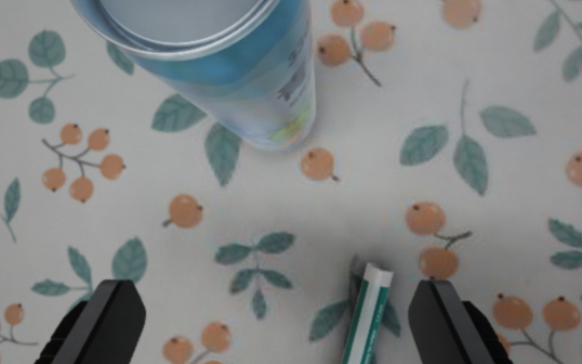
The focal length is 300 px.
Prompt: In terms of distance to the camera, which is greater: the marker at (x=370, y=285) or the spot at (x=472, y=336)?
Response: marker at (x=370, y=285)

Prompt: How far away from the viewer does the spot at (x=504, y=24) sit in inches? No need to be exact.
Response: 8

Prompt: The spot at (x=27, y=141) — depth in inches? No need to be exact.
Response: 9

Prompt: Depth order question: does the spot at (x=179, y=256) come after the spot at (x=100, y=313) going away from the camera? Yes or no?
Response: yes

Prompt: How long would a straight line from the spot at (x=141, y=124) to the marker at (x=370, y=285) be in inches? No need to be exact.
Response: 8

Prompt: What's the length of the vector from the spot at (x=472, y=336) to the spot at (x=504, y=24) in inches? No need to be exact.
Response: 8

